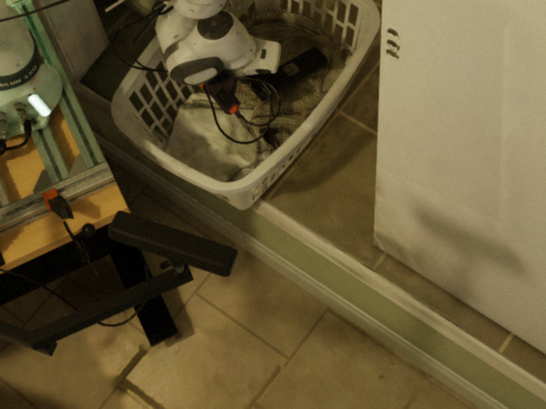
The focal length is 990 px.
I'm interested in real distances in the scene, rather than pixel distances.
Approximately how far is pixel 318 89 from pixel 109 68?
0.55 m

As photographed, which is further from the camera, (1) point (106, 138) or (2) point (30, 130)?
(1) point (106, 138)

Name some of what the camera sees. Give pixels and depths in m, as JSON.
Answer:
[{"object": "white laundry basket", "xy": [126, 126], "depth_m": 2.102}]

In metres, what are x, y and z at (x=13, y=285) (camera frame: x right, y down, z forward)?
(-0.667, 0.209, 2.543)

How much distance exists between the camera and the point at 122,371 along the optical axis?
8.319 feet

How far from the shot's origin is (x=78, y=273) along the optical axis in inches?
104.95

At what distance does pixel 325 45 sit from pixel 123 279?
78.2cm

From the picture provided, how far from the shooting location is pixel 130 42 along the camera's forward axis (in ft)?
8.23

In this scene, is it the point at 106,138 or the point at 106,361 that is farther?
the point at 106,138

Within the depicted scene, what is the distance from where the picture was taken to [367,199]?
7.423ft

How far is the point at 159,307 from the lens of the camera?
8.179 ft

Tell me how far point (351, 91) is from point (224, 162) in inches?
14.57

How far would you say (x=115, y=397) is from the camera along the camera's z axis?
250.6 centimetres

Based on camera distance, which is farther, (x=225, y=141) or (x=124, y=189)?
(x=124, y=189)

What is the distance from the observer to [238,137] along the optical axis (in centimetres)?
229.9

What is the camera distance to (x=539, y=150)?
1.47 metres

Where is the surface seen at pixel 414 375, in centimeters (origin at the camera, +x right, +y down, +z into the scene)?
(35.2, 42.8, 247.2)

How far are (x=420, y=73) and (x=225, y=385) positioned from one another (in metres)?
1.23
